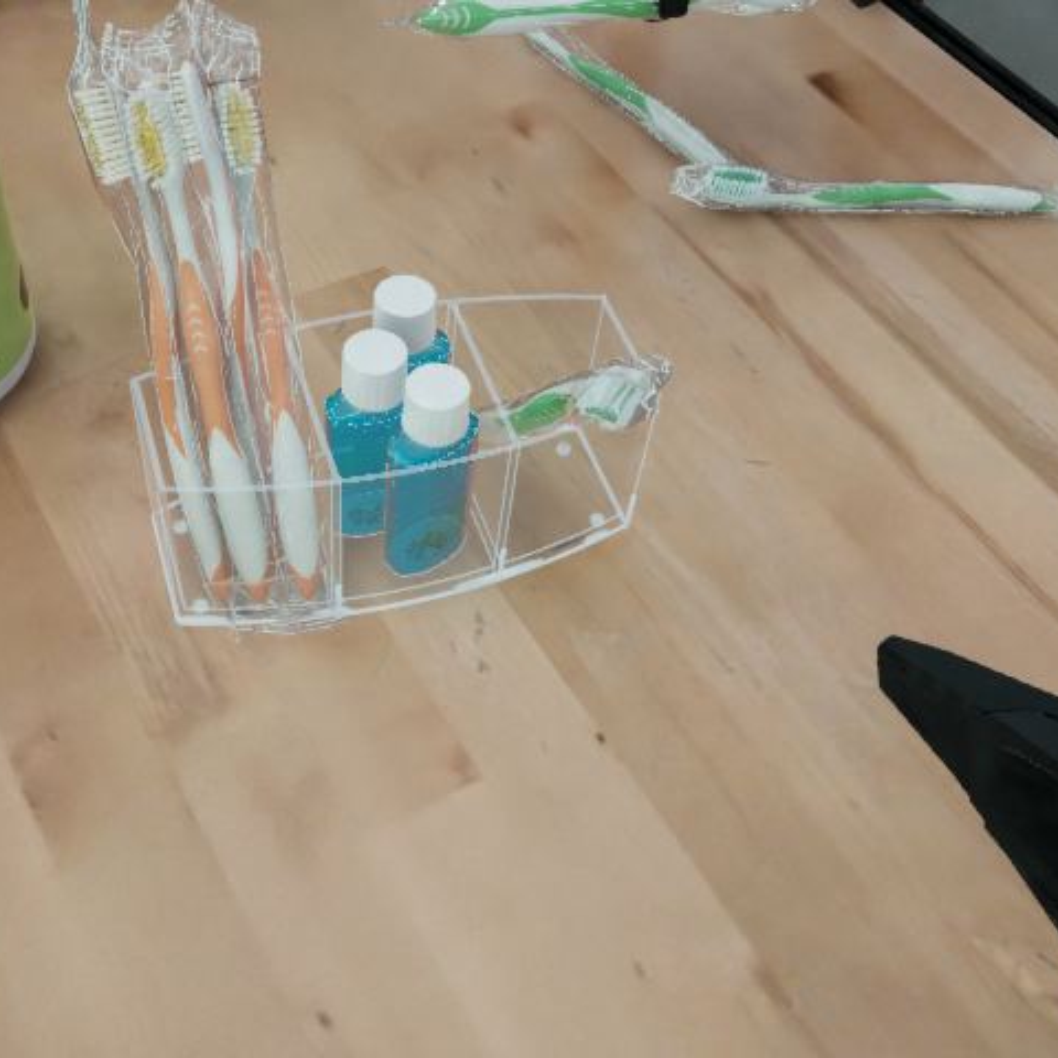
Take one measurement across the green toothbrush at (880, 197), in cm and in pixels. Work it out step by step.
Real size: about 18.9 cm
Edges: (672, 182), (1046, 209)
Size in the image = sqrt((1046 - 672)^2 + (209 - 182)^2) = 375 px
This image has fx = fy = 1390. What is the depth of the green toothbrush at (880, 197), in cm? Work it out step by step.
Distance from the camera = focal length * real size / size in the image = 1390 * 18.9 / 375 = 70.1 cm
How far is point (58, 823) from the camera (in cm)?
46.3
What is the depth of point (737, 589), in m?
0.54
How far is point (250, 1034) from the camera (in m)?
0.42
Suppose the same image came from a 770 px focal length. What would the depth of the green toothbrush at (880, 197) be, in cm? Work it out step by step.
Distance from the camera = focal length * real size / size in the image = 770 * 18.9 / 375 = 38.8 cm
